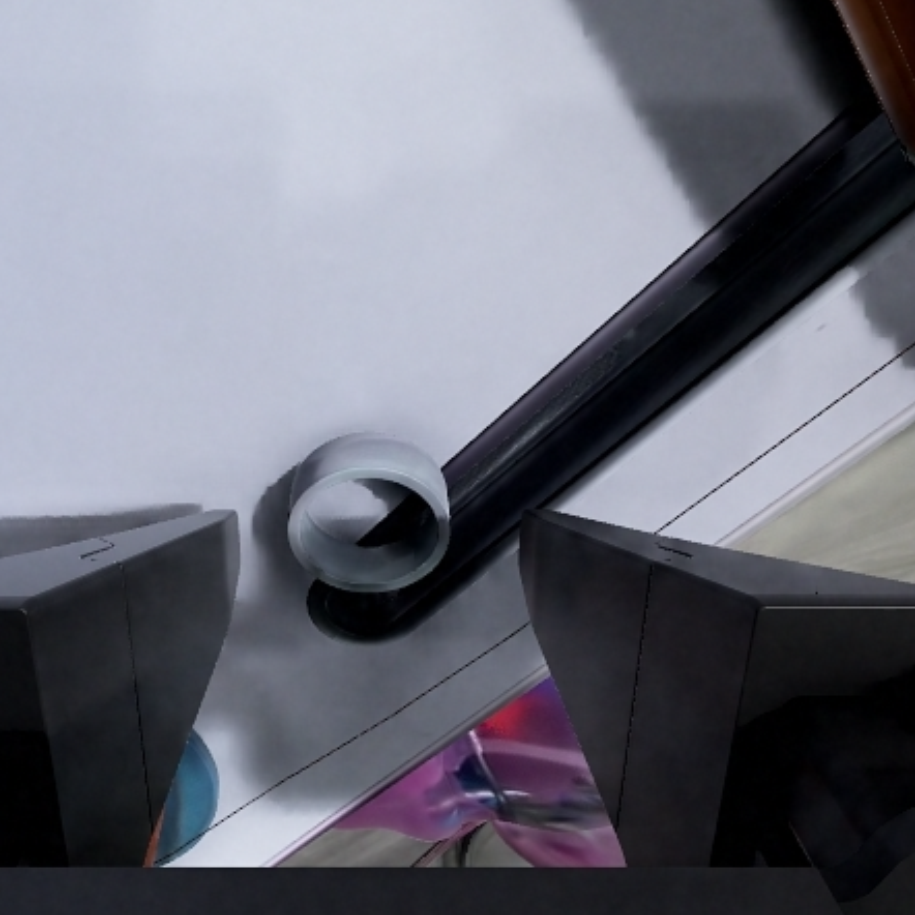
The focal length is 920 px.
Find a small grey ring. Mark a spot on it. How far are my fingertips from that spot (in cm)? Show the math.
Where the fingertips would meet: at (379, 530), depth ≈ 15.2 cm
Small grey ring: at (321, 562), depth ≈ 15.9 cm
Ahead = object depth - fingertip depth = 15.9 - 15.2 = 0.7 cm
Right of the fingertips ≈ -1.0 cm
Down from the fingertips ≈ 0.6 cm
Distance = √(ahead² + right² + down²) = √(0.7² + (-1.0)² + 0.6²) = 1.4 cm
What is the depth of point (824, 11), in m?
0.12
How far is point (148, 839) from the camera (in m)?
0.11
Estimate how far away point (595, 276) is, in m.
0.14
